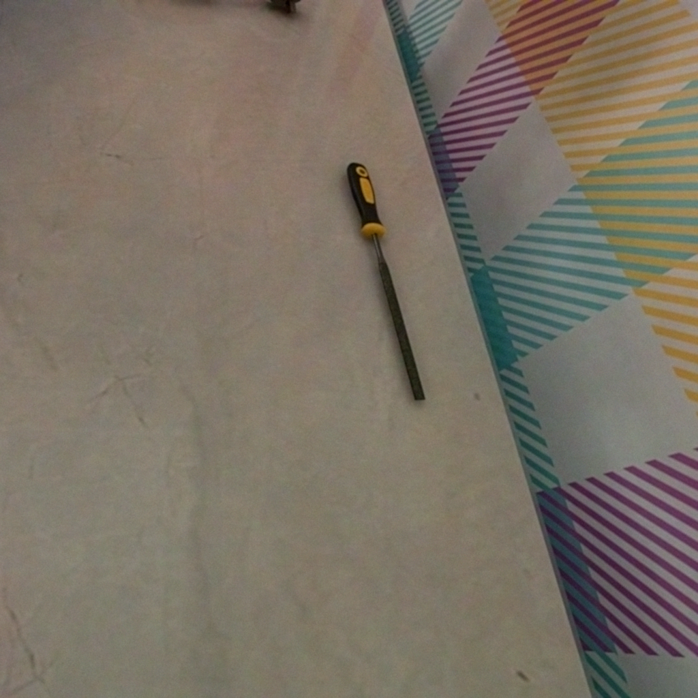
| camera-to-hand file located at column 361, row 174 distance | 0.302 m |
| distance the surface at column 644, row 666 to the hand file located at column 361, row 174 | 0.323 m |
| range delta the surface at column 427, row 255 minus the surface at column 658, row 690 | 0.091 m |
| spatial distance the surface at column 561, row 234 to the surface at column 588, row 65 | 0.112 m |
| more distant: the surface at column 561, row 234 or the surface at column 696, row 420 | the surface at column 561, row 234 |
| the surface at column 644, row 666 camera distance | 0.225 m |
